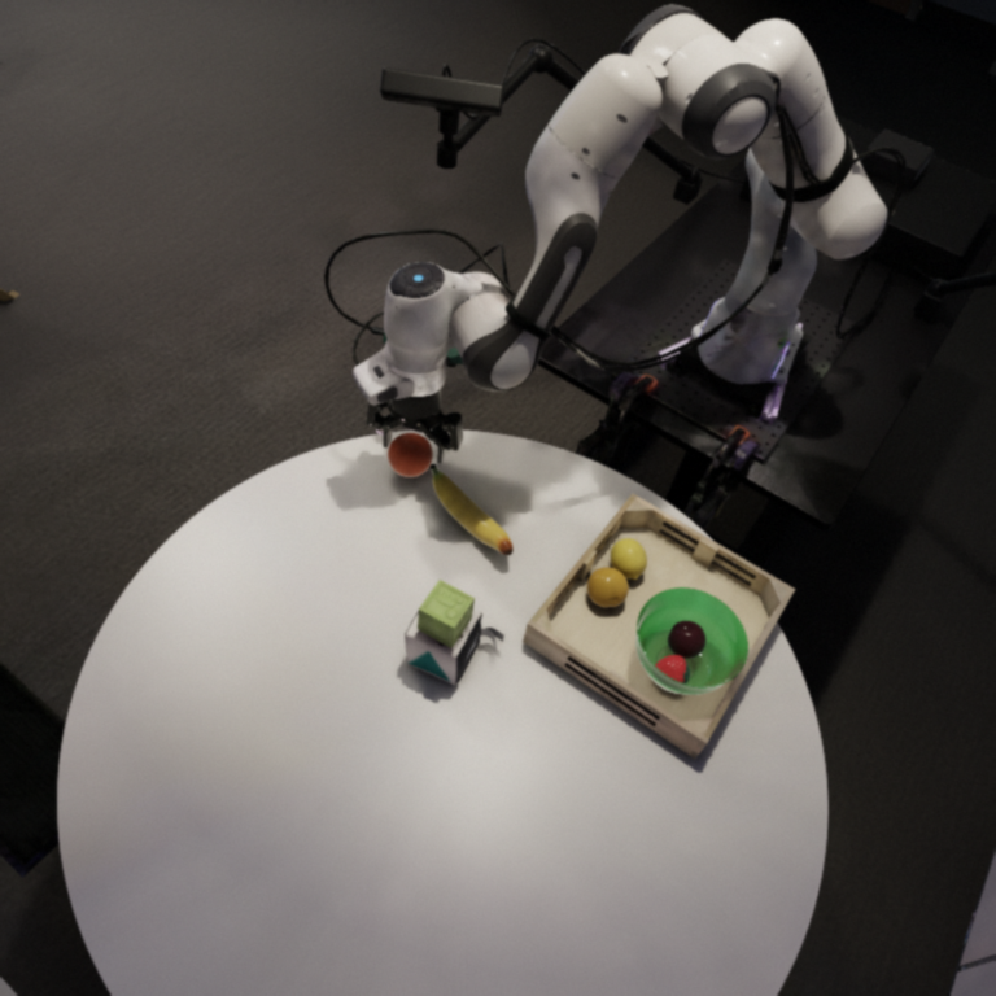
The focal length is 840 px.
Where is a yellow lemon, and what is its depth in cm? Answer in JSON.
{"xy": [628, 549], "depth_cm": 124.7}
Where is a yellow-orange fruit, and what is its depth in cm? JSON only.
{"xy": [610, 588], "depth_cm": 120.5}
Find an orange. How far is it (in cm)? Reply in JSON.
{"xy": [407, 454], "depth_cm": 131.0}
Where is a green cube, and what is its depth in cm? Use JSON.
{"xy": [440, 610], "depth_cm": 107.0}
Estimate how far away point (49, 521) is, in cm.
210.4
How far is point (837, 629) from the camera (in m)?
2.151
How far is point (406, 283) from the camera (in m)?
1.071
